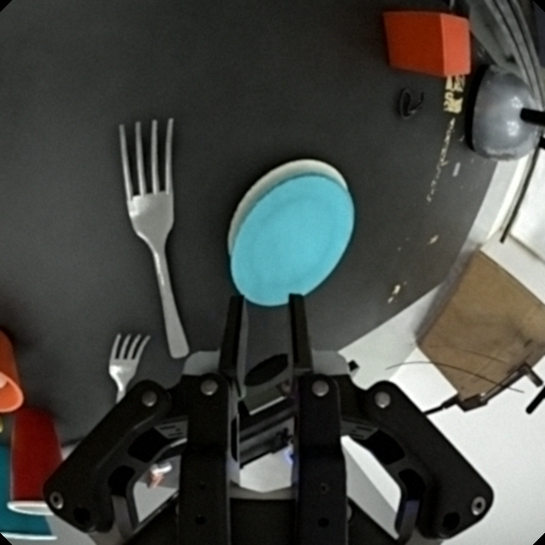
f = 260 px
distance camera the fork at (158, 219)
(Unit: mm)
128 millimetres
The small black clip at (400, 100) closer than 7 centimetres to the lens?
no
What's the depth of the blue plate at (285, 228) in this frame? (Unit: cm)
16.7 centimetres
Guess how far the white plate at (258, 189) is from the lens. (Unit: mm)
144 millimetres
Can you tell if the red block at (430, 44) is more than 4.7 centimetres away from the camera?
yes
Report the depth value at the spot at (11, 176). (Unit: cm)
7.2 centimetres
